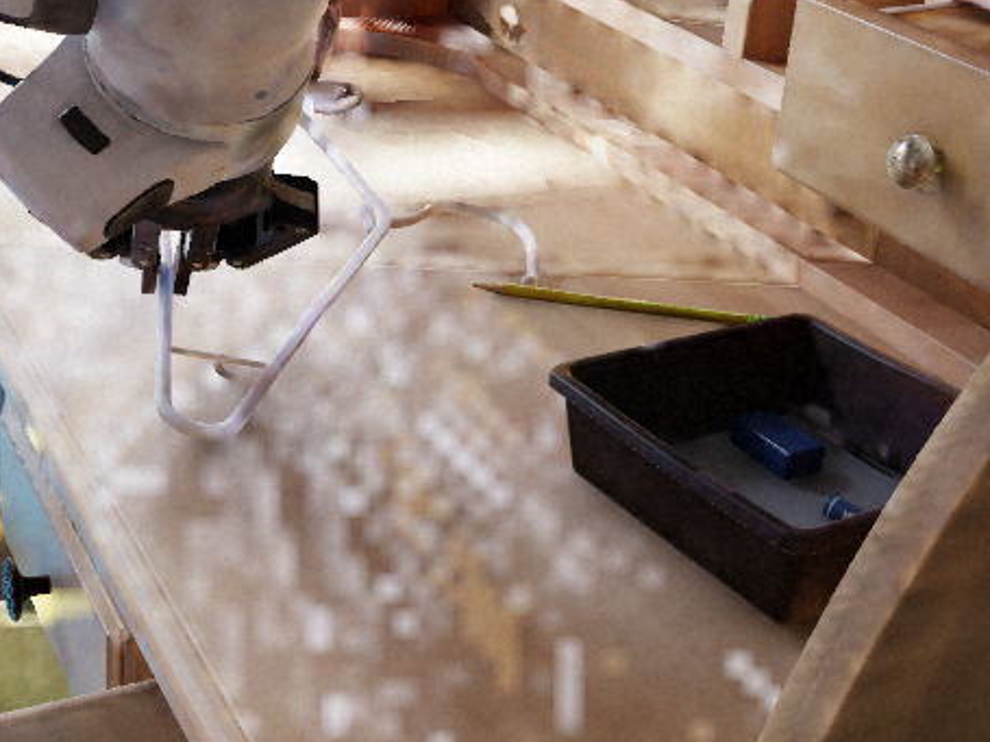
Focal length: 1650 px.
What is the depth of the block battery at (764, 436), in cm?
80.9
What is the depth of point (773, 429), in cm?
80.2
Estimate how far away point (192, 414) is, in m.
0.79
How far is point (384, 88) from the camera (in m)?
1.33
